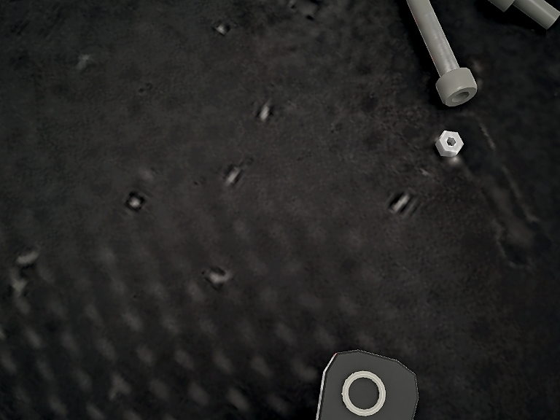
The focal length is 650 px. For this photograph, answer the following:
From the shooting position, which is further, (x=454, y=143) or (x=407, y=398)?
(x=454, y=143)

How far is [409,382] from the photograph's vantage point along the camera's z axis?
109 millimetres

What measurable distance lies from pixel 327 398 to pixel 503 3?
0.330 ft

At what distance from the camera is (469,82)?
14.4cm

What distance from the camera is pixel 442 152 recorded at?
0.481 feet

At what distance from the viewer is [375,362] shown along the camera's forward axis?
0.109 meters

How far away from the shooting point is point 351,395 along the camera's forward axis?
0.355 ft

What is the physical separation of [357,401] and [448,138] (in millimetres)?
66

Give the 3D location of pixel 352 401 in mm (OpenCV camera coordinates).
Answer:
(12, 32, 108)

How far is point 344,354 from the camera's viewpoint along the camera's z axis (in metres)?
0.110

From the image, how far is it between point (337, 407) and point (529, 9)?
0.103 metres

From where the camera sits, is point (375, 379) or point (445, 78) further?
point (445, 78)

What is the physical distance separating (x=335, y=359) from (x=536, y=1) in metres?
0.098

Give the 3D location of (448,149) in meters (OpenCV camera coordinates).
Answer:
(0.038, -0.014, 0.146)

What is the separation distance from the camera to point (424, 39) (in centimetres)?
15.2

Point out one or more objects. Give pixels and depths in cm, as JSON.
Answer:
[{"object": "long bolt", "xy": [457, 78], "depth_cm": 14.4}, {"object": "small nut", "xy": [448, 151], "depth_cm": 14.5}]

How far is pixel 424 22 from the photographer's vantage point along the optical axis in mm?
151

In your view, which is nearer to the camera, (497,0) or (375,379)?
(375,379)
